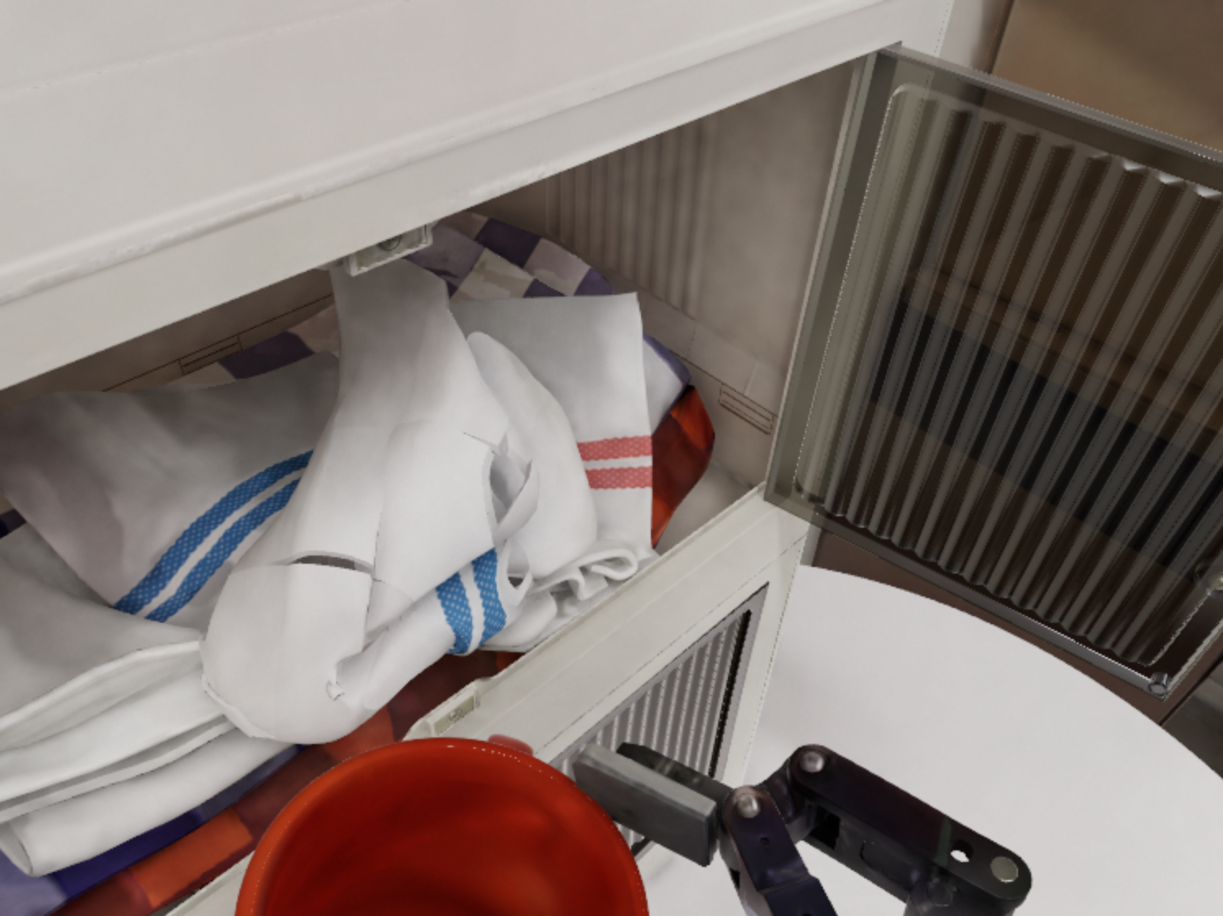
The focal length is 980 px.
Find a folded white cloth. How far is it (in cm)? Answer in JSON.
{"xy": [197, 780], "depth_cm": 33.1}
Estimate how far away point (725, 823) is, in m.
0.222
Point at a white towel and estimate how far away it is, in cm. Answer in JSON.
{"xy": [441, 431], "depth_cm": 33.5}
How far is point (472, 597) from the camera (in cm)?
35.4
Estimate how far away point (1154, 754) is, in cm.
77.3
